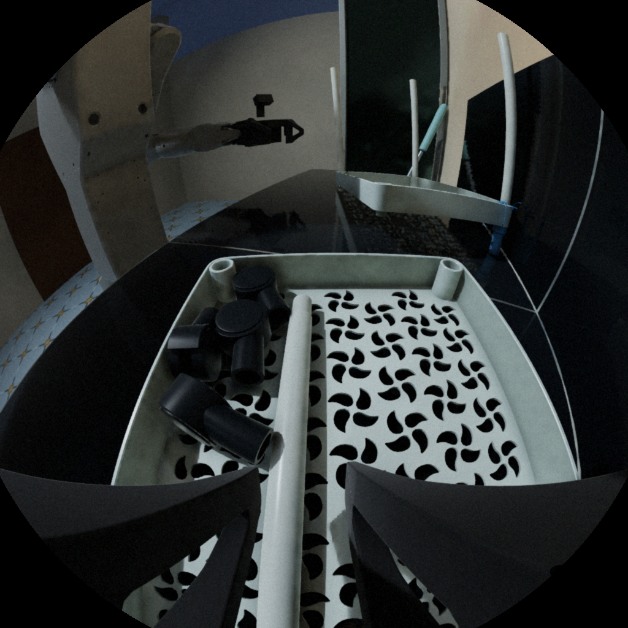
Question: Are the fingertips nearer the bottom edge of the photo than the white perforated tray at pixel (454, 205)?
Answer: Yep.

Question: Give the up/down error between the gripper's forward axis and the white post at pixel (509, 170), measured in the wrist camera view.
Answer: Roughly 24.0 cm up.

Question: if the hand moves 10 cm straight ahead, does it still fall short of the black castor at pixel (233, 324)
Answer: Nope.

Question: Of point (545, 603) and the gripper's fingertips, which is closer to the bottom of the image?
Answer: Point (545, 603) is nearer the bottom of the image than the gripper's fingertips.

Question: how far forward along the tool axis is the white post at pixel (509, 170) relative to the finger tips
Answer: Around 11.2 cm to go.

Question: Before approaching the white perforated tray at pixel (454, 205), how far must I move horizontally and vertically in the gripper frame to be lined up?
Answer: Shift 16.0 cm right and 18.6 cm up.

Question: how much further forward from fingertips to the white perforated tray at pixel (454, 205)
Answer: Approximately 14.5 cm.

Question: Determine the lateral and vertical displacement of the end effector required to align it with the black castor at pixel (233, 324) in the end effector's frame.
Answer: Jog 4.1 cm left and 5.1 cm up.

